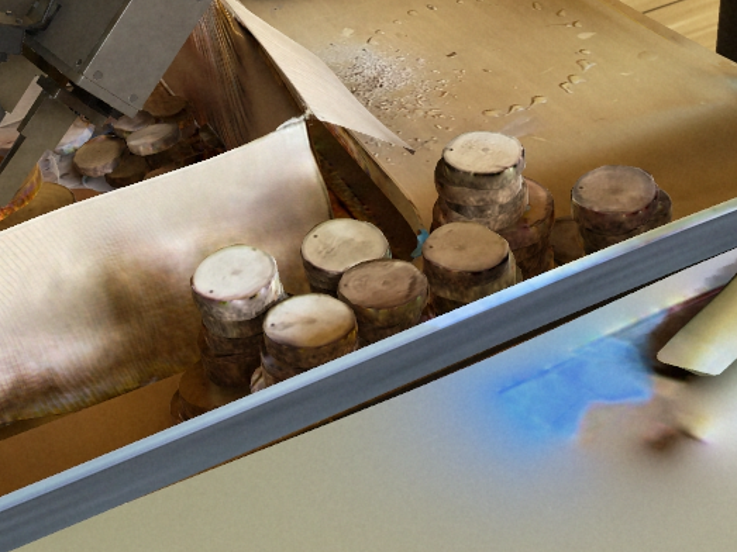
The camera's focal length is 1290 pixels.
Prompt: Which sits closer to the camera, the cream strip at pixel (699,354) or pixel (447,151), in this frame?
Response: the cream strip at pixel (699,354)

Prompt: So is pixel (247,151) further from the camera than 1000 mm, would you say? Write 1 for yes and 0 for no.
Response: 0

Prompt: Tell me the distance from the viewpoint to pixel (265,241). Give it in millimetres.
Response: 761 mm

